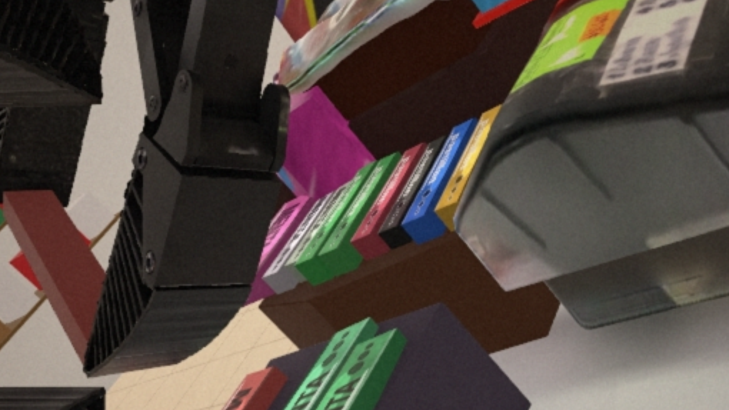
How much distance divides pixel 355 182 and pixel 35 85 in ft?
1.115

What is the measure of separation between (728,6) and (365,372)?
0.639 ft

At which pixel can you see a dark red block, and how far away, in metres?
[55, 256], 0.269 metres

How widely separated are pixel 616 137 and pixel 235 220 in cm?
15.6

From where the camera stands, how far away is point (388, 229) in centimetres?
42.9

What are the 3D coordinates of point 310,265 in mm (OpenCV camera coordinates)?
(-28, 32, 458)

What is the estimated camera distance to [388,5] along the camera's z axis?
0.440 metres

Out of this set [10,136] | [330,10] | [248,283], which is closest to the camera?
[248,283]

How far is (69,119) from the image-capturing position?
0.979ft

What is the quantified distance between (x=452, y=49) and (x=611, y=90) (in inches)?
6.58

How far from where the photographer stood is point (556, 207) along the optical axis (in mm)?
332

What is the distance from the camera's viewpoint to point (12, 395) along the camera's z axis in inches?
7.11

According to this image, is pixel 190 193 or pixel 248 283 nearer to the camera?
pixel 190 193

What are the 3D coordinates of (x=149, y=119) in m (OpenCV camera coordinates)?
(-0.050, -0.020, 0.203)

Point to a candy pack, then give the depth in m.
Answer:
(322, 235), 0.471 m

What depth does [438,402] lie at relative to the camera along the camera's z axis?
34.9cm

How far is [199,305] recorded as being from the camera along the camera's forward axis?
0.211 metres

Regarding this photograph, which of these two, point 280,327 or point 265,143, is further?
point 280,327

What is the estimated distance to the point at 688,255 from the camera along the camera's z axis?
346 millimetres
